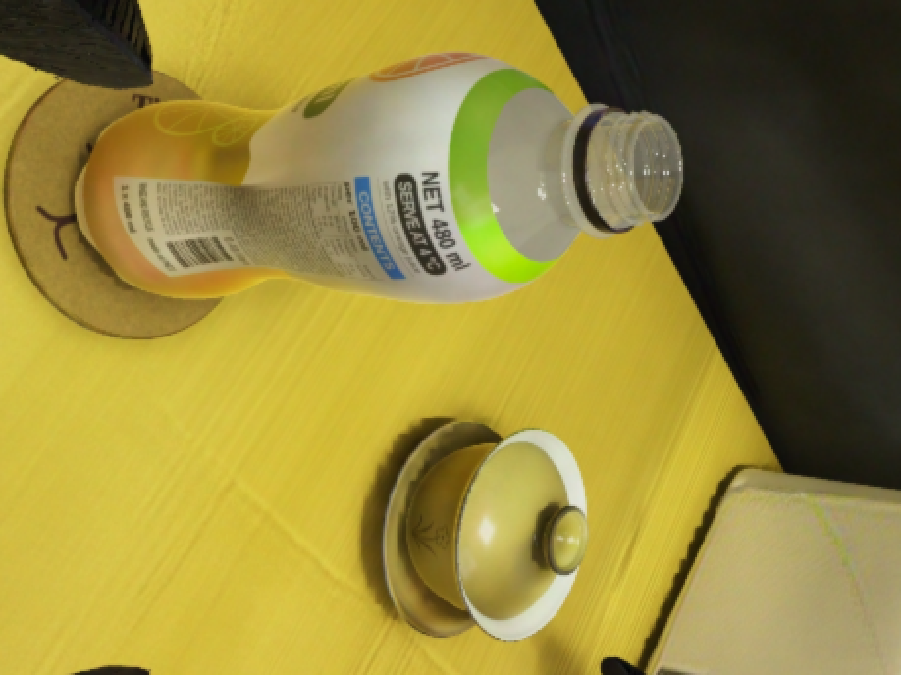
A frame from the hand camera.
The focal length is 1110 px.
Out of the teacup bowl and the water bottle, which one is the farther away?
the teacup bowl
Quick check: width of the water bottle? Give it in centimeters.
6.0 cm
